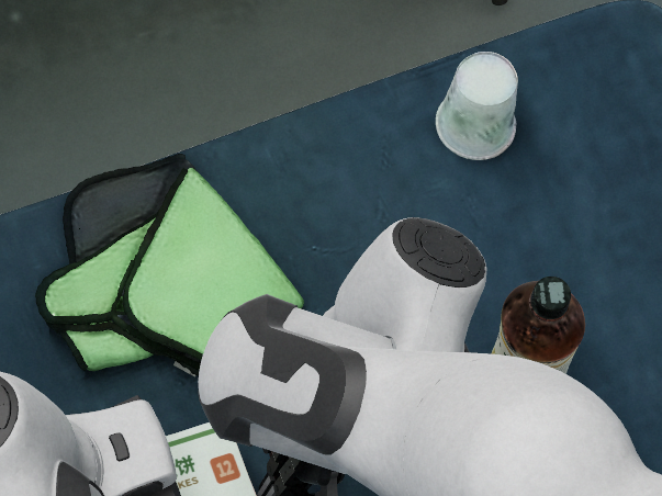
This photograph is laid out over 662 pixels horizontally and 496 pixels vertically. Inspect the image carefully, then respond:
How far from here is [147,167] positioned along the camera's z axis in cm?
170.1

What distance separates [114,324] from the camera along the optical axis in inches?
63.83

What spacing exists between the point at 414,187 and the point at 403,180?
0.039 feet

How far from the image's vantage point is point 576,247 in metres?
1.703

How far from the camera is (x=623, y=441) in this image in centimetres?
94.2

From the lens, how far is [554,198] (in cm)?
172.2

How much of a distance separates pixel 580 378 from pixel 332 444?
0.614m

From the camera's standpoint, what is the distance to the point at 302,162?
1.723 m

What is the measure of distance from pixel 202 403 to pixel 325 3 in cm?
148.7

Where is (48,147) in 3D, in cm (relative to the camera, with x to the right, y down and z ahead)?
(-37.8, -13.5, 255.4)

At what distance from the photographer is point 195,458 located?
1.525 meters

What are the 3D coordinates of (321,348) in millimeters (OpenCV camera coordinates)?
(-6, 59, 1113)

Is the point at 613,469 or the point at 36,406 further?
the point at 36,406

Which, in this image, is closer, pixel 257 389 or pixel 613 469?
pixel 613 469

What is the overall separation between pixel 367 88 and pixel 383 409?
0.747 m

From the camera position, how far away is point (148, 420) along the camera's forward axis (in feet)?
4.430

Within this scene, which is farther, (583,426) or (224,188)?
(224,188)
